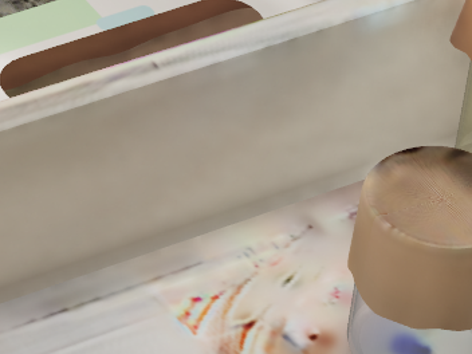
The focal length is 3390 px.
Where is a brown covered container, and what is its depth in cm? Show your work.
Position in the image: (447, 239)
Endpoints: (405, 325), (459, 148)
Size in the image = sqrt((459 - 405)^2 + (325 - 148)^2) = 185 px
Physical size: about 8.3 cm
Depth = focal length * physical size / size in the image = 3390 * 8.3 / 185 = 152.1 cm
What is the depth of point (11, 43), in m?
1.589
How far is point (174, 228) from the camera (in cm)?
156.2
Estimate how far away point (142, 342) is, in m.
1.508
